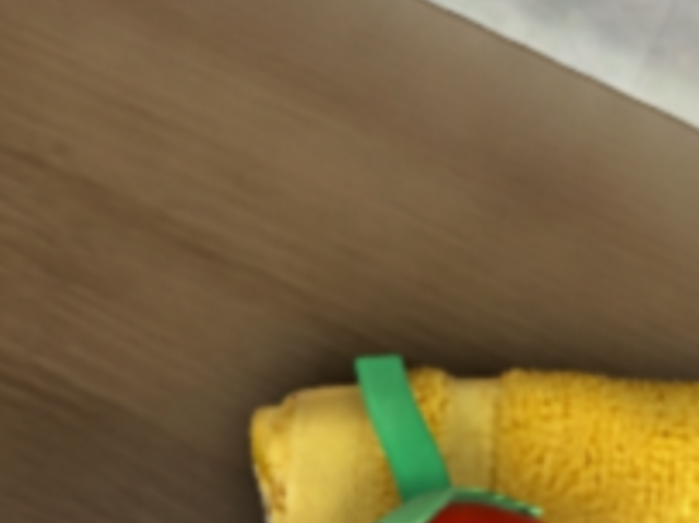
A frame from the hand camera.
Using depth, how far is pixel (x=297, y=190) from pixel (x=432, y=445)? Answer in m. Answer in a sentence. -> Pixel (x=297, y=190) and pixel (x=432, y=445) are 0.061 m apart.
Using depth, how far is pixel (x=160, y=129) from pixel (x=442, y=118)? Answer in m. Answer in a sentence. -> Pixel (x=160, y=129) and pixel (x=442, y=118) are 0.060 m apart.
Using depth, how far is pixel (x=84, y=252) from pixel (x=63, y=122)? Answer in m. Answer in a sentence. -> Pixel (x=84, y=252) and pixel (x=63, y=122) are 0.028 m apart.
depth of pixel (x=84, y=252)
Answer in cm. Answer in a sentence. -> From where the picture was taken, pixel (x=84, y=252) is about 25.3 cm away.
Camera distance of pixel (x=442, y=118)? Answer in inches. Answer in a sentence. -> The camera is separated from pixel (x=442, y=118) by 9.4 in.
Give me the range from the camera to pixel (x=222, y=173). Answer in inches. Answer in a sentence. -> The range from the camera to pixel (x=222, y=173) is 9.7 in.
